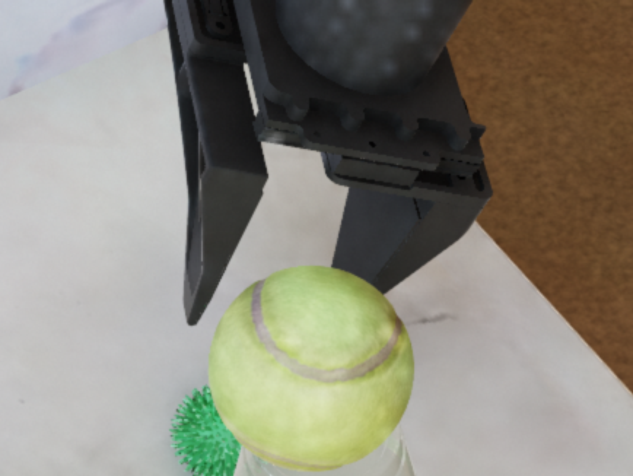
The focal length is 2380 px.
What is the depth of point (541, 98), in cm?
220.7
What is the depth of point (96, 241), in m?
0.968
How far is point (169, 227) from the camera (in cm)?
97.2
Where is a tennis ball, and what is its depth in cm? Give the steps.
Pixel: (304, 333)
Endpoints: (311, 265), (311, 471)
Size in pixels = 471 - 265 = 206 px
True size ~ 6.3 cm
Depth = focal length * true size / size in pixels = 2380 * 6.3 / 206 = 72.8 cm
